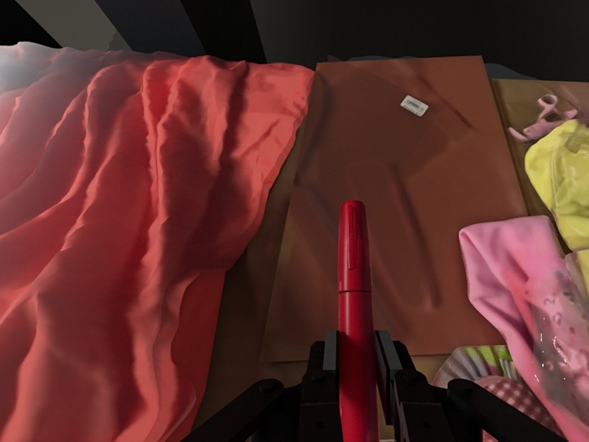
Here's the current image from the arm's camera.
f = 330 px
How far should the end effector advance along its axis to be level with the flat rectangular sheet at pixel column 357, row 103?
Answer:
185 mm.
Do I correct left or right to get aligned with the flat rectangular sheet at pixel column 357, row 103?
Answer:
Right.
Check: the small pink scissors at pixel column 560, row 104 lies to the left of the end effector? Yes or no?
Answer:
No.
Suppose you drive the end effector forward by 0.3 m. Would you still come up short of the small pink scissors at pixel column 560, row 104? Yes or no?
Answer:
No.
